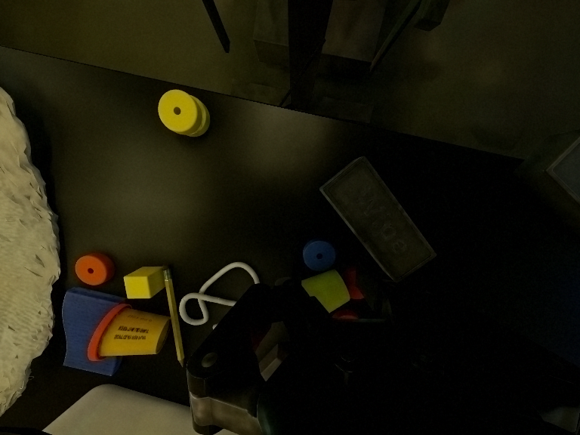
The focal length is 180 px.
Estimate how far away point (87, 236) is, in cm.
20.8
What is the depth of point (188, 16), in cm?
79.5
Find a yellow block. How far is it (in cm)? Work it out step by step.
Location: (150, 285)
Endpoints: (144, 266), (144, 298)
Apparent span = 298 - 266 = 32 px
Actual span ~ 3.6 cm
Distance from the camera = focal length * actual span / apparent span = 180 * 3.6 / 32 = 20.2 cm
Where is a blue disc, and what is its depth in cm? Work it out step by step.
Location: (325, 249)
Endpoints: (303, 254), (336, 254)
Apparent span = 336 - 303 = 33 px
Actual span ~ 3.6 cm
Distance from the camera = focal length * actual span / apparent span = 180 * 3.6 / 33 = 19.6 cm
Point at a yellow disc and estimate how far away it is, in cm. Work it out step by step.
Location: (175, 114)
Endpoints: (166, 126), (193, 98)
Apparent span = sqrt((193 - 166)**2 + (126 - 98)**2) = 39 px
Actual span ~ 3.6 cm
Distance from the camera = focal length * actual span / apparent span = 180 * 3.6 / 39 = 16.6 cm
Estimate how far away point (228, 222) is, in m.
0.203
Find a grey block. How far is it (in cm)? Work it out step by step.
Location: (353, 196)
Endpoints: (340, 170), (414, 271)
Apparent span = sqrt((414 - 340)**2 + (271 - 170)**2) = 125 px
Actual span ~ 12.8 cm
Distance from the camera = focal length * actual span / apparent span = 180 * 12.8 / 125 = 18.4 cm
